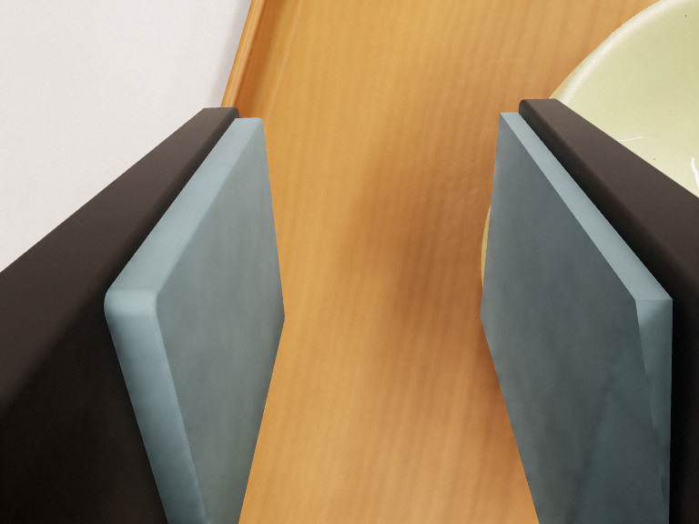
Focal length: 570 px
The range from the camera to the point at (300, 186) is 17.1 centimeters.
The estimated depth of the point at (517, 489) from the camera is 17.8 centimeters.
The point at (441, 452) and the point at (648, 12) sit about 12.9 centimeters from each other.
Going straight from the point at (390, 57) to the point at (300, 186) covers 4.9 centimeters.
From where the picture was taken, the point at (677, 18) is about 12.3 centimeters away.
